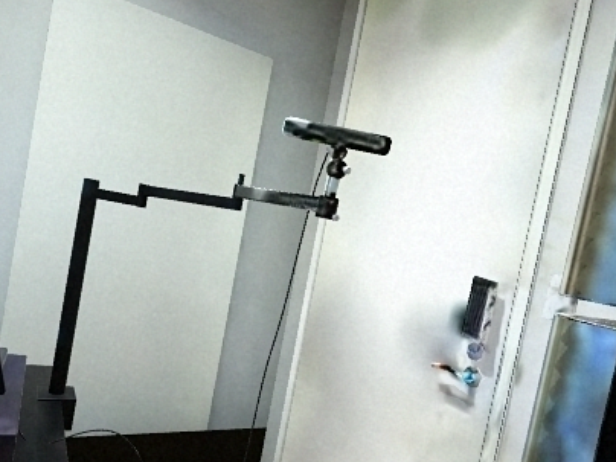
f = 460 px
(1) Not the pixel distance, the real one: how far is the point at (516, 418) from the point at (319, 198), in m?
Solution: Roughly 0.99 m in a straight line.
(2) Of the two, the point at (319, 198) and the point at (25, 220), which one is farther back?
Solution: The point at (25, 220).
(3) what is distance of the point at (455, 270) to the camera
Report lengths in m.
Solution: The camera is 1.58 m from the point at (455, 270).
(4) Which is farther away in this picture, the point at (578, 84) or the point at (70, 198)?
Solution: The point at (70, 198), by depth.
